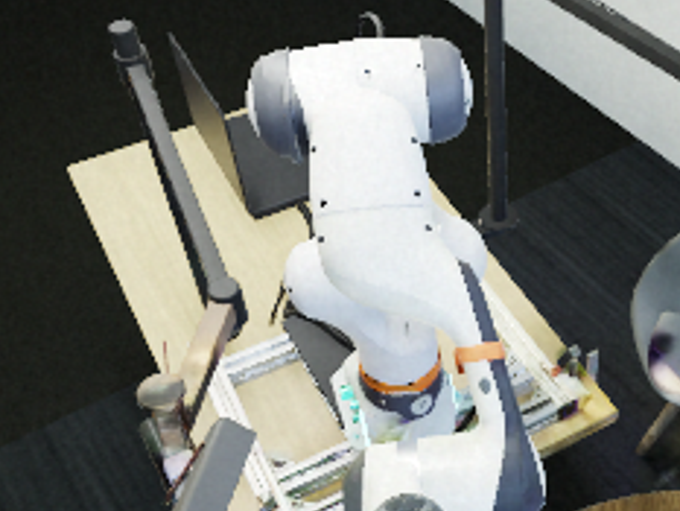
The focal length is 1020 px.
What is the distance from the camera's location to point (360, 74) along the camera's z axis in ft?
3.280

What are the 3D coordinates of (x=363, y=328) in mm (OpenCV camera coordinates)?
(31, 93, 1322)

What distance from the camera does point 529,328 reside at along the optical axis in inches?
68.03

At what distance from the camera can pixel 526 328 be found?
5.672ft

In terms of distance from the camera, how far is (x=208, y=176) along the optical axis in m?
2.115

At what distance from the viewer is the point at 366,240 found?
2.984 feet

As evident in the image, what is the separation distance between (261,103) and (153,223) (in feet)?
3.472

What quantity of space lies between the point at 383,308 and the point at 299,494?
688mm

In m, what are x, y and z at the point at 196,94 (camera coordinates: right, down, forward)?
(-0.252, -0.291, 1.998)

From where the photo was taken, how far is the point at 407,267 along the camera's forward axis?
91.1cm

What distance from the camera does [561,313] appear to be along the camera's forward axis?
2.876 m

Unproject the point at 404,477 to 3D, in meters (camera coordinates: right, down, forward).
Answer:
(0.055, 0.193, 0.887)

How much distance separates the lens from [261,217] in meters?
2.002

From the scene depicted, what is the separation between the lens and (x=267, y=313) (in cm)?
183.0
